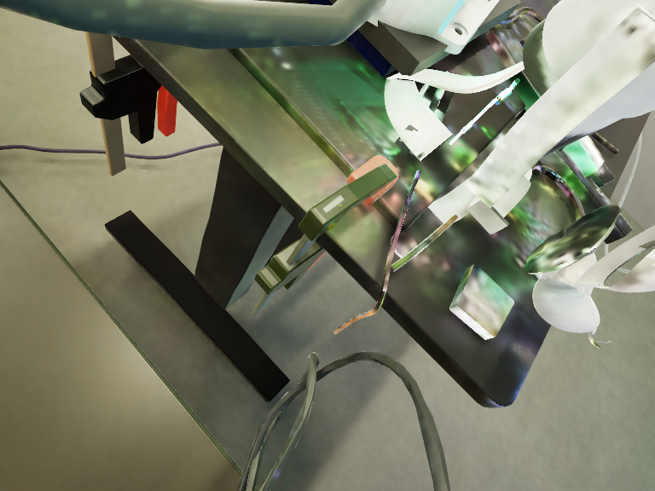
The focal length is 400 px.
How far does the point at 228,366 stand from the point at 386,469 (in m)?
0.495

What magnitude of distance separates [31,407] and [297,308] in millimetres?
883

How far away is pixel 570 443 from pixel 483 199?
1.400m

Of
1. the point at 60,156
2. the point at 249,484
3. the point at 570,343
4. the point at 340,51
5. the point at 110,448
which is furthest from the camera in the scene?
the point at 570,343

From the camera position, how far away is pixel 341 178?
0.324m

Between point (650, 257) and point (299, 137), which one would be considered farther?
point (299, 137)

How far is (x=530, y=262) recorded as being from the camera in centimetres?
29.4

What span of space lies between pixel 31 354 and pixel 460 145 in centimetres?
38.5

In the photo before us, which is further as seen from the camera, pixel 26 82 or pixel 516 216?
pixel 26 82

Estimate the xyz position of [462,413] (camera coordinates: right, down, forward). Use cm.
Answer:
(40.1, 50.0, 120.0)

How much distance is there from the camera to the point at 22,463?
0.871 feet

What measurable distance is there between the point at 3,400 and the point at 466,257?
13.98 inches

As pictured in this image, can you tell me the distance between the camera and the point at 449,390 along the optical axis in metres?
1.216

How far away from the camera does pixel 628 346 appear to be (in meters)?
1.558

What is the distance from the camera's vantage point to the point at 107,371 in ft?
0.992

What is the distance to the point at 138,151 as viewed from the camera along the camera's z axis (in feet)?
3.843

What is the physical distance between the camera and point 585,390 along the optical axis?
139.7 centimetres

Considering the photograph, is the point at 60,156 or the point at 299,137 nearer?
the point at 299,137

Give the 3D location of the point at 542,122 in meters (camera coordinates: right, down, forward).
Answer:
(0.114, -0.065, 0.214)

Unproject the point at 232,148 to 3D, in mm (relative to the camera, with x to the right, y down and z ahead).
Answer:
(-73, -75, 312)

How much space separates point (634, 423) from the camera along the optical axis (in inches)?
55.79

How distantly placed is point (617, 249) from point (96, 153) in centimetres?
117.2

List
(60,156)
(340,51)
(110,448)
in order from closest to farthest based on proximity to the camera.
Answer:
1. (110,448)
2. (340,51)
3. (60,156)
